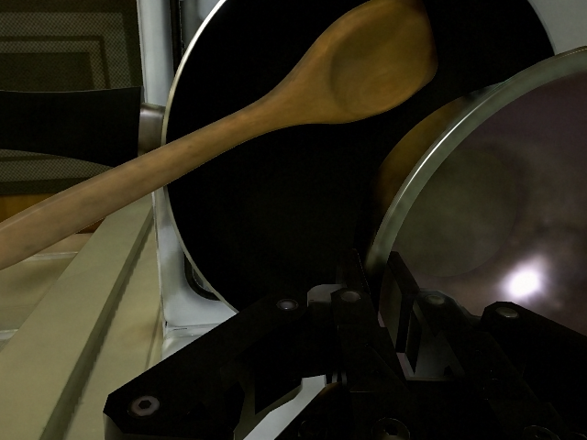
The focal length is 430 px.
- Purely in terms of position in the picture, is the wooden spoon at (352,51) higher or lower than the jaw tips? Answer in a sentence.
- In the picture, the wooden spoon at (352,51) appears higher than the jaw tips.
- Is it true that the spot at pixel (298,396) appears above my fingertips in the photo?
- No.
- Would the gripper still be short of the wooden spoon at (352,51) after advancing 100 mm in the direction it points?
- yes
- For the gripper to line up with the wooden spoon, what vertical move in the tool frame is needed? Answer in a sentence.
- The TCP, moving up or down in the tool frame to center on the wooden spoon, needs to go 89 mm up.
